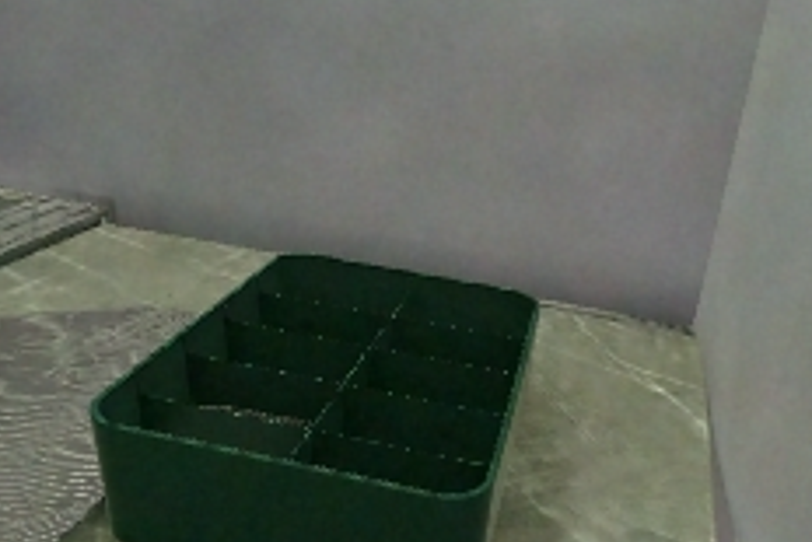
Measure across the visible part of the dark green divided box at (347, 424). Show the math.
True size ≈ 24.8 cm
Edge pixels: (126, 372), (510, 463)
Size in pixels = sqrt((510 - 126)^2 + (463 - 372)^2) = 395 px
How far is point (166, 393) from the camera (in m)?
0.538
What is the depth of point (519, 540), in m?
0.522
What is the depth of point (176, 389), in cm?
55.1
